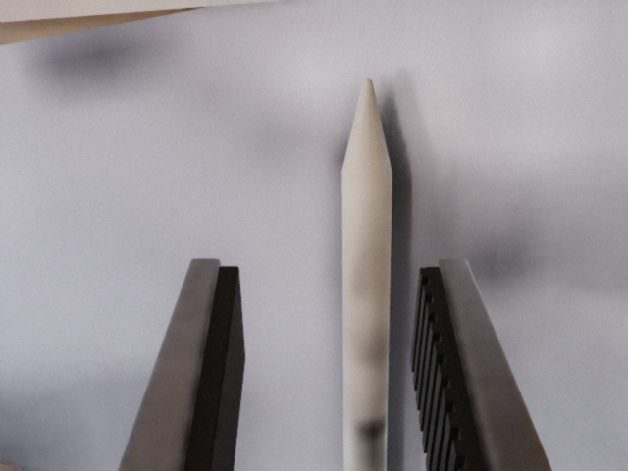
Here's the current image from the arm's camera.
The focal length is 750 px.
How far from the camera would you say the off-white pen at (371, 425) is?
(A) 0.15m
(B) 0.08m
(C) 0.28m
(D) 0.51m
(A)
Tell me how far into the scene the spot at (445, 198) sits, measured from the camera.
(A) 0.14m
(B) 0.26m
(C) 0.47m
(A)
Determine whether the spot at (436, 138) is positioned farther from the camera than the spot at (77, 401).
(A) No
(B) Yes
(A)
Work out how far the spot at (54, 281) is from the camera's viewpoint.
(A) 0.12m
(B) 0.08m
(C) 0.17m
(C)
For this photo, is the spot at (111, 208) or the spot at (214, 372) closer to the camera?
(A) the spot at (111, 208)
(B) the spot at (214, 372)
(B)
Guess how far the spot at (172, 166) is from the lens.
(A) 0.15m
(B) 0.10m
(A)
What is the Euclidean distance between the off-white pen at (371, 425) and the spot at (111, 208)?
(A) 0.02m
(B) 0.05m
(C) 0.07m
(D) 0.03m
(C)
